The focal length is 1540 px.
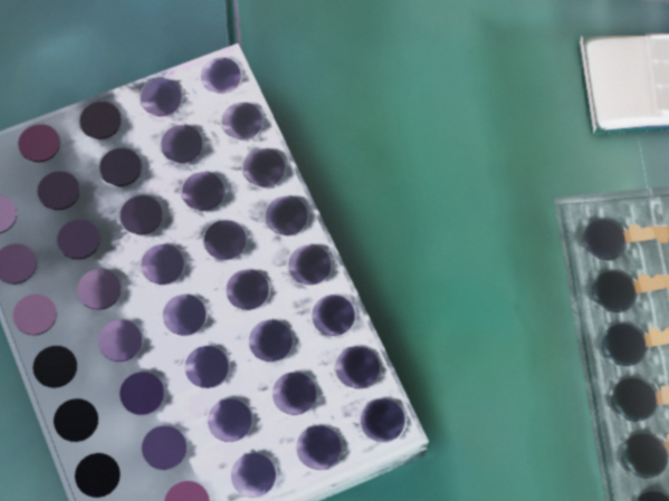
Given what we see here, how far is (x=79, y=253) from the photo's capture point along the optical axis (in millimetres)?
1417

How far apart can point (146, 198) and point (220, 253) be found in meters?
0.090

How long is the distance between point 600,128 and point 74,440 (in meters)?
0.599

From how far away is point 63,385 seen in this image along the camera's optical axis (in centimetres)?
136.8

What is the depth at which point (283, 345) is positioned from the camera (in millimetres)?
1385

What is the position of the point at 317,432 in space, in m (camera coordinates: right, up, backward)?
(-0.015, -0.160, -1.353)

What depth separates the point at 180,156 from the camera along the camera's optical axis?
145.7cm

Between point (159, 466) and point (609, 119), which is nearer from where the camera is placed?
point (159, 466)

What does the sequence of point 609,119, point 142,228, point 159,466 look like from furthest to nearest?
point 609,119 > point 142,228 > point 159,466

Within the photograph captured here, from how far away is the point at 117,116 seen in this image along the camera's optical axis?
1473 mm

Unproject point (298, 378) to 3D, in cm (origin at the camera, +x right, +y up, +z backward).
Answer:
(-3.2, -11.5, -137.3)

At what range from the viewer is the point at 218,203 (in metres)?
1.439

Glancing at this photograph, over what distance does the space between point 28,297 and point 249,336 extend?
205mm

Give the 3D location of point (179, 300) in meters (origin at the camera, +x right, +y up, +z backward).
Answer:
(-0.141, -0.046, -1.400)

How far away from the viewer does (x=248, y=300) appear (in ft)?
4.597

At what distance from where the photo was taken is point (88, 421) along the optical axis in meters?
1.354

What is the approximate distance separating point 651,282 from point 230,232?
15.91 inches

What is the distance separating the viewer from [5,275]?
1407 millimetres

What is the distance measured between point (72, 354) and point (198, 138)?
9.52 inches

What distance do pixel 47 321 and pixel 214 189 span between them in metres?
0.199

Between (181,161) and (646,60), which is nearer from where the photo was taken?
(181,161)

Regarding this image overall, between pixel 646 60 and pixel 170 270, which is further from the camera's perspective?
pixel 646 60

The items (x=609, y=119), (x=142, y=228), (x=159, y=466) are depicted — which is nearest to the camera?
(x=159, y=466)
